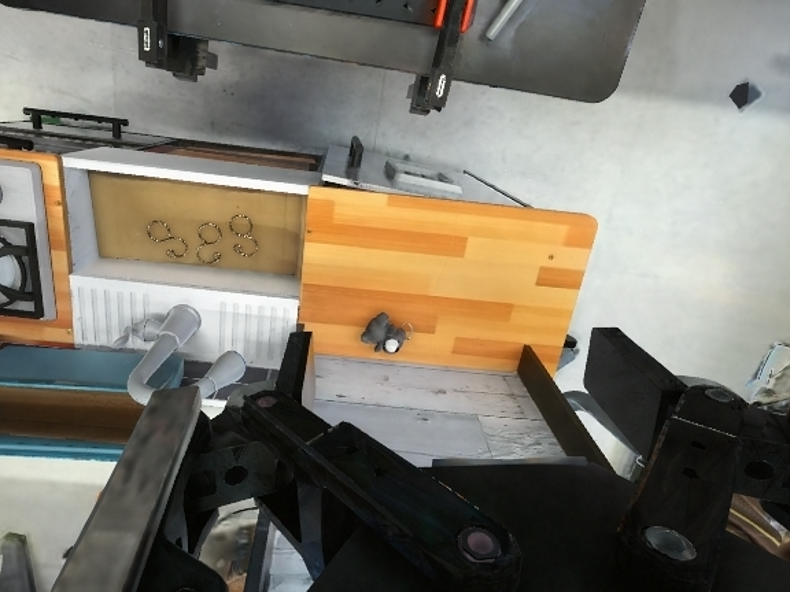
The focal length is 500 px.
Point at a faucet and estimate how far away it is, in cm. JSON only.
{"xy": [174, 325], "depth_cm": 66.7}
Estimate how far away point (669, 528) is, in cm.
7.1
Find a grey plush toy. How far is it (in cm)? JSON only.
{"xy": [386, 330], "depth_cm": 70.7}
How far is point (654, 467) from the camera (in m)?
0.083
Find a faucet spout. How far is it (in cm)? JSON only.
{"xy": [140, 388], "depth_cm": 53.0}
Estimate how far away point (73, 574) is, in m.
0.066
